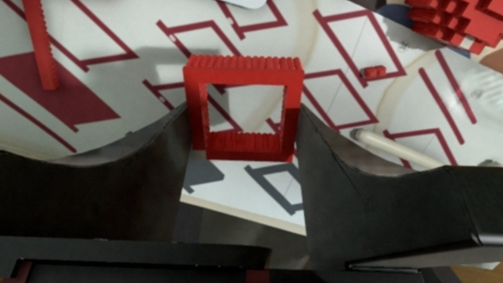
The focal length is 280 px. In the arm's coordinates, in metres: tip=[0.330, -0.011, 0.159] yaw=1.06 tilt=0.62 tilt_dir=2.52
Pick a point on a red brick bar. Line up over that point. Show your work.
Red brick bar: pixel (33, 11)
Spot straight below the gripper: (241, 69)
Error right in the image ≈ -0.127 m
Error up in the image ≈ 0.036 m
Image right, in the arm's axes = (cos(yaw), sin(yaw)) = (cos(1.06), sin(1.06)) = (0.489, 0.872)
Image up, in the arm's axes = (-sin(yaw), cos(yaw)) = (-0.872, 0.489)
Move = error right · image right + error up · image up = -0.127 · (0.489, 0.872) + 0.036 · (-0.872, 0.489) = (-0.093, -0.093) m
Target = tip + move = (0.330, -0.011) + (-0.093, -0.093) = (0.237, -0.104) m
Length of the move = √((-0.093)² + (-0.093)²) = 0.132 m
Lined up to begin with (within 0.02 m)? 0.132 ≥ 0.02, so no
